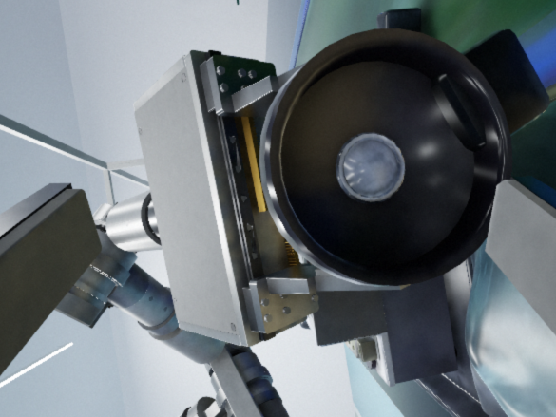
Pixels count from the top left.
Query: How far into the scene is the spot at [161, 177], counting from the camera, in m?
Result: 0.238 meters.
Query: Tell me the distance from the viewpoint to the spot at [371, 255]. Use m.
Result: 0.122 meters.
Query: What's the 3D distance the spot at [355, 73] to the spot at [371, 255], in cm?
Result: 5.9 centimeters.
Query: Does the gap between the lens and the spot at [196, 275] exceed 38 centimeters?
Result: No.
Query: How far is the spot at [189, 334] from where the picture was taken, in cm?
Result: 45.2 centimeters.
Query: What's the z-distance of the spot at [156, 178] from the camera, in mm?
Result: 243 millimeters.
